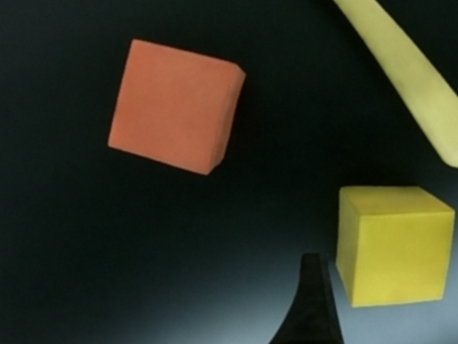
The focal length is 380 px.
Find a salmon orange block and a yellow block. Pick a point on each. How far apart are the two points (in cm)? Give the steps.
Salmon orange block: pixel (193, 118), depth ≈ 11.2 cm
Yellow block: pixel (413, 241), depth ≈ 11.6 cm
Offset across the image ≈ 8.0 cm
Depth offset = 11.6 - 11.2 = 0.4 cm
Straight-line distance = sqrt(offset across the image^2 + depth offset^2) = sqrt(8.0^2 + 0.4^2) = 8.0 cm
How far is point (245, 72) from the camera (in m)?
0.15
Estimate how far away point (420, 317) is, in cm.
15.5
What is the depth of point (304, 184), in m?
0.15
